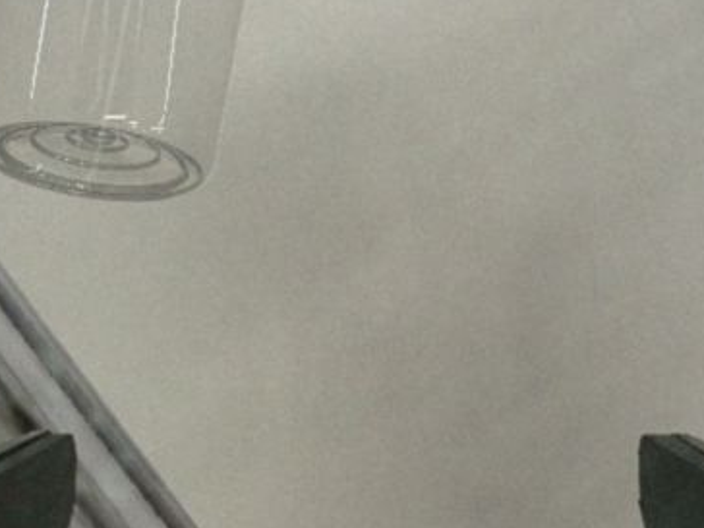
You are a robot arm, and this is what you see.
Prompt: In three-dimensional space, how far apart are pixel (616, 196) and pixel (349, 215)?
Response: roughly 71 mm

Prompt: Length of the straight line joining pixel (347, 33) and pixel (209, 441)?
Response: roughly 126 mm

Prompt: What's the camera's distance to pixel (616, 196)?
Response: roughly 293 mm

Prompt: Measured from the camera, is pixel (209, 441) farther than pixel (347, 33)? Reply YES or NO.
Response: YES

Prompt: Pixel (244, 403) is how far from the camera?
Response: roughly 326 mm

Prompt: Give me the range from the camera to pixel (488, 248).
Response: roughly 302 mm

